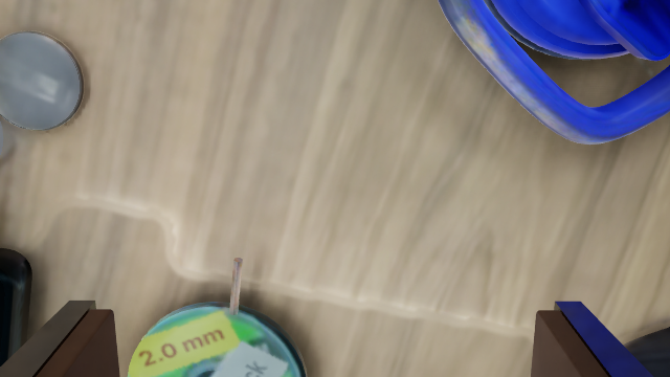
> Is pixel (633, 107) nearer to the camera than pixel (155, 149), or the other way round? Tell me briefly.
Looks like pixel (633, 107).
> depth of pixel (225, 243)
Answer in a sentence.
The camera is 0.175 m from pixel (225, 243).
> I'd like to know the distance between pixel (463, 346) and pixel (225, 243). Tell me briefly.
Approximately 0.072 m.
